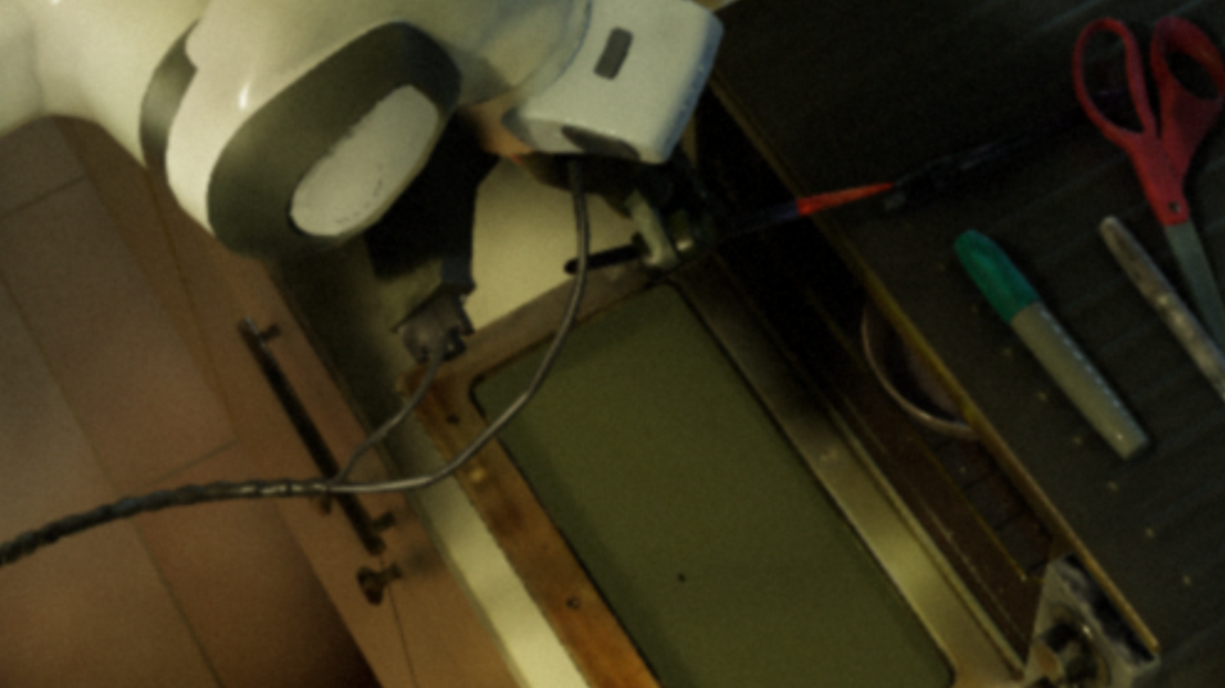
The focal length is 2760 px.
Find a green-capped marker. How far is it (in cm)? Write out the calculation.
Position in the image: (1065, 374)
Opposite edges: (1023, 309), (1139, 454)
Span in the image = √((1139 - 1023)² + (454 - 309)²) = 186 px
Actual span ≈ 8.9 cm
Distance = focal length × actual span / span in the image = 2760 × 8.9 / 186 = 132.1 cm
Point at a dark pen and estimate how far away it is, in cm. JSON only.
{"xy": [1003, 147], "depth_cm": 136.5}
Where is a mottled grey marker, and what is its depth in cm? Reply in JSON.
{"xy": [1211, 367], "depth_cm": 130.1}
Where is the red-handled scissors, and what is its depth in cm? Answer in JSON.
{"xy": [1181, 107], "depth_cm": 136.3}
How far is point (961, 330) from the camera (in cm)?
132.8
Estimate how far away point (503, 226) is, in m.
1.667
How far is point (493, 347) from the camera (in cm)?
154.8
